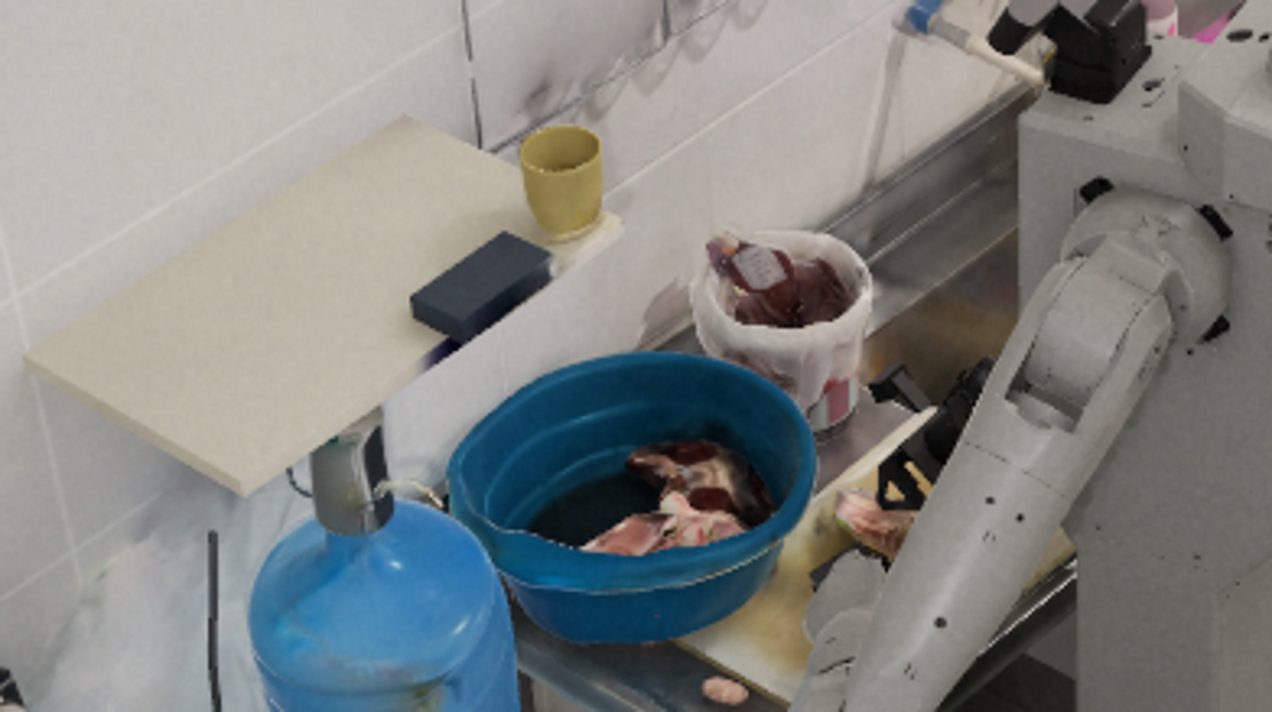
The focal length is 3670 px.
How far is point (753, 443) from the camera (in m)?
4.128
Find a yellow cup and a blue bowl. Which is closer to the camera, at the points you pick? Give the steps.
Yellow cup: at (561, 206), depth ≈ 357.5 cm
Blue bowl: at (561, 427), depth ≈ 416.3 cm
Comparison: 357.5 < 416.3
Closer: yellow cup
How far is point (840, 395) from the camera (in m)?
4.214
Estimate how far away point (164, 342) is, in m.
3.528
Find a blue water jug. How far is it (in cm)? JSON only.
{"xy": [388, 658], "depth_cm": 365.0}
